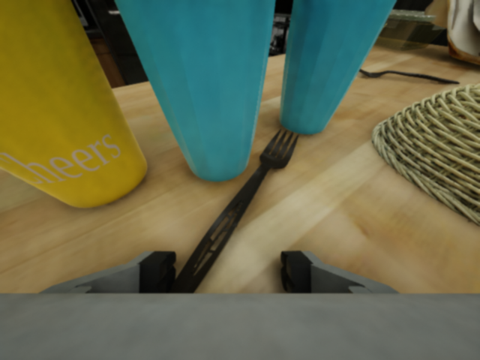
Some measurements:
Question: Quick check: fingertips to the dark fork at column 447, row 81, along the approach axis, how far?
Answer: 17.0 centimetres.

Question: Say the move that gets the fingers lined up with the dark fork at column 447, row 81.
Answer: 35.0 centimetres right and 21.6 centimetres up.

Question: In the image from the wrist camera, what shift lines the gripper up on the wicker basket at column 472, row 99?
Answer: 17.6 centimetres right and 10.5 centimetres up.

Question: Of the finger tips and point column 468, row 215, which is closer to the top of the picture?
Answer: Point column 468, row 215.

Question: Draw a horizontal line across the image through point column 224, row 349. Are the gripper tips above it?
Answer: Yes.

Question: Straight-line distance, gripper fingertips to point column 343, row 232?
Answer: 7.5 centimetres.

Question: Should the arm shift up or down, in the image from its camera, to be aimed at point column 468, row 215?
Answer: Up.

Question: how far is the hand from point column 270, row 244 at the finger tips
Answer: 2.7 centimetres.

